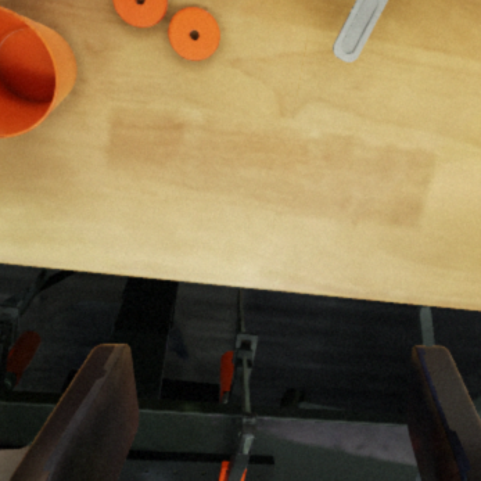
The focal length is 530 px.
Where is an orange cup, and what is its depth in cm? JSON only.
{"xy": [13, 51], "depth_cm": 37.8}
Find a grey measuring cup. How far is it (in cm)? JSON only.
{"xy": [350, 33], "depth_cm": 35.8}
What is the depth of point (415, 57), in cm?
42.3
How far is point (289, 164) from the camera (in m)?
0.437
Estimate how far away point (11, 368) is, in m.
0.524
